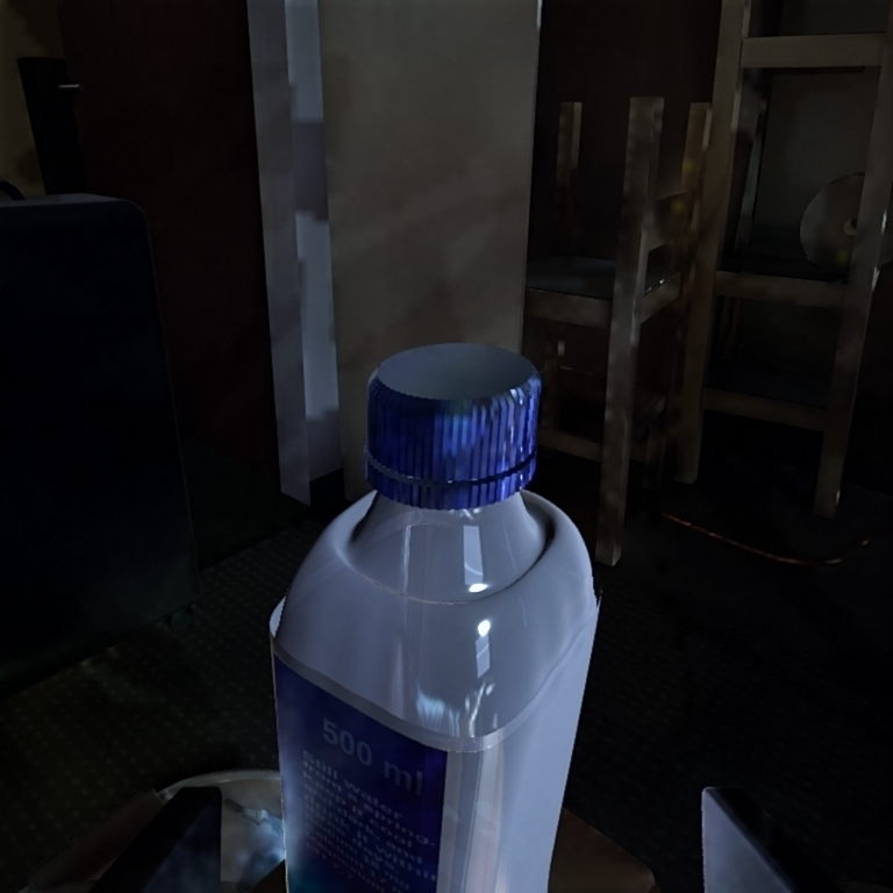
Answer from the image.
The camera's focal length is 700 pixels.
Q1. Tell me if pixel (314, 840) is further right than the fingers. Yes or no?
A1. No.

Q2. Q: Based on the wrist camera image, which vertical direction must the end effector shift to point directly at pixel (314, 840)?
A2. down

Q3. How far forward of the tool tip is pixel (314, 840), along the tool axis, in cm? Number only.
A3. 1.9

